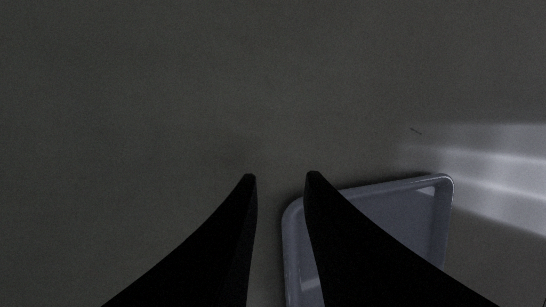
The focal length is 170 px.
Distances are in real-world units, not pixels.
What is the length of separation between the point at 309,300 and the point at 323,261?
228 millimetres

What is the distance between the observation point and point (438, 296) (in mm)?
28

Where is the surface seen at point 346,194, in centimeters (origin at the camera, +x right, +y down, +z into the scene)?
(8.6, 4.8, 19.4)

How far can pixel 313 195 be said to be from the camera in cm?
6.5

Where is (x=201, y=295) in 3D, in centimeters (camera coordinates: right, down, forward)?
(-1.2, 2.4, 2.8)

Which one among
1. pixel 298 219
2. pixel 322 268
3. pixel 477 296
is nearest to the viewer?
pixel 477 296

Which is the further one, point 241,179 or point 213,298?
point 241,179

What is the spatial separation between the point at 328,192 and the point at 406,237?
0.277 metres

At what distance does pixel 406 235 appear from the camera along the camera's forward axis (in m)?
0.244

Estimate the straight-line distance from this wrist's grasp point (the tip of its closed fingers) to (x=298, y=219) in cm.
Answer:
13.1

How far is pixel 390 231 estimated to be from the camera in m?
0.235

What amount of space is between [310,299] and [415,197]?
0.203 metres

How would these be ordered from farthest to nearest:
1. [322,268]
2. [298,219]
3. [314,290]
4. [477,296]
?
[314,290]
[298,219]
[322,268]
[477,296]

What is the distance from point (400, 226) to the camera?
0.239m

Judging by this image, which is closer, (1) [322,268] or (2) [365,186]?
(1) [322,268]

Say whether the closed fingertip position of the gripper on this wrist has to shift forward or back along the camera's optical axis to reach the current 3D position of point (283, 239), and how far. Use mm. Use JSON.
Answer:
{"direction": "forward", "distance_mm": 101}

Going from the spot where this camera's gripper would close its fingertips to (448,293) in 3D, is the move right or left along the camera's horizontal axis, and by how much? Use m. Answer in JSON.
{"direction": "right", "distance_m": 0.026}

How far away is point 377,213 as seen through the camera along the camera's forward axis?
224 mm

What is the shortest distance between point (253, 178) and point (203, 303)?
4.9 cm

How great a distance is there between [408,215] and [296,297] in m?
0.192

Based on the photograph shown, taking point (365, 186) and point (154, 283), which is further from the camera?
point (365, 186)

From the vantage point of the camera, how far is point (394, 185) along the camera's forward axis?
20.9 cm

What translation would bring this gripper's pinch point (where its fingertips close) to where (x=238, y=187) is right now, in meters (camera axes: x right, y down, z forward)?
(-0.018, -0.004, -0.018)

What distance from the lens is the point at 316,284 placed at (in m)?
0.218

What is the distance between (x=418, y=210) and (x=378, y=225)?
7.1cm

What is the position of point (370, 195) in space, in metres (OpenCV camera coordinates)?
(0.127, 0.055, 0.216)

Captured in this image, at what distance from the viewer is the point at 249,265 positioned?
2.52 inches
